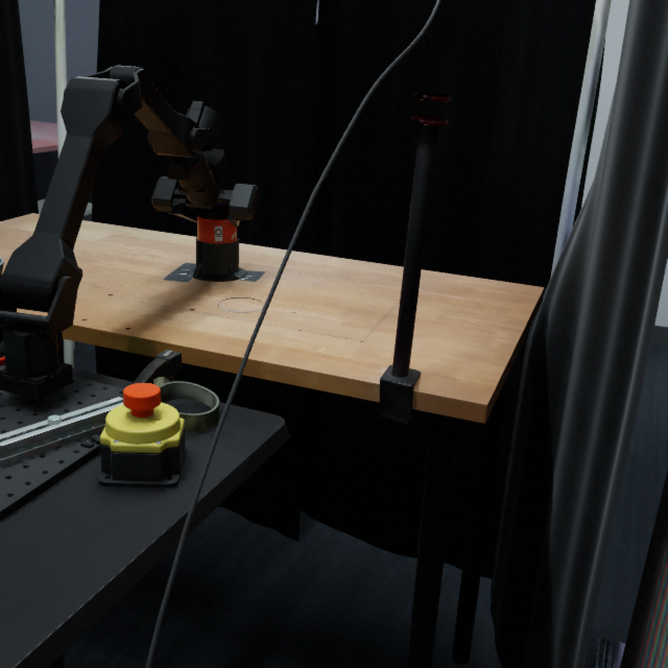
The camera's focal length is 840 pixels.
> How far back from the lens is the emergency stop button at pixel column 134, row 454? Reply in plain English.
It's about 87 cm away.
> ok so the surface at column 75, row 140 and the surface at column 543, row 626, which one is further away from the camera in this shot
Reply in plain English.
the surface at column 543, row 626
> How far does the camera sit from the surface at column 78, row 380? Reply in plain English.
Estimated at 110 cm.
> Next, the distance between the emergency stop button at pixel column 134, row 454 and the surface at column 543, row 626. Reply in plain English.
Close to 86 cm.
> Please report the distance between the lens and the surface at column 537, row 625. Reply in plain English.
Maybe 146 cm.
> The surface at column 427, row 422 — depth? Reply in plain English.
Around 208 cm.
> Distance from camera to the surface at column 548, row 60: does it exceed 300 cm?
No
